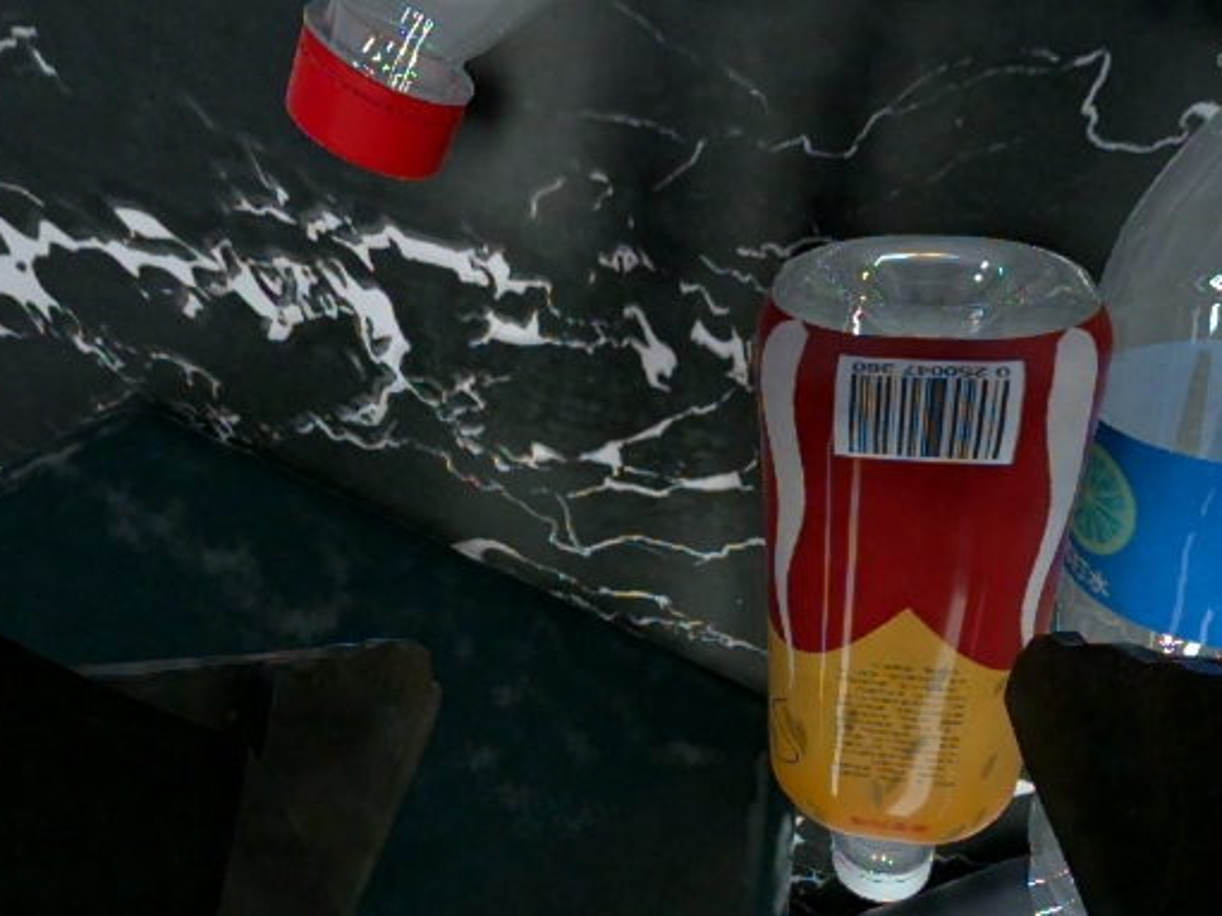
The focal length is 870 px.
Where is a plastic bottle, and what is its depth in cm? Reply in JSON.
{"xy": [917, 355], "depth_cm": 14.9}
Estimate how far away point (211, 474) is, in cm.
25.4
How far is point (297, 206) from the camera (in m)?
0.23
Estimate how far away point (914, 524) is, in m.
0.17
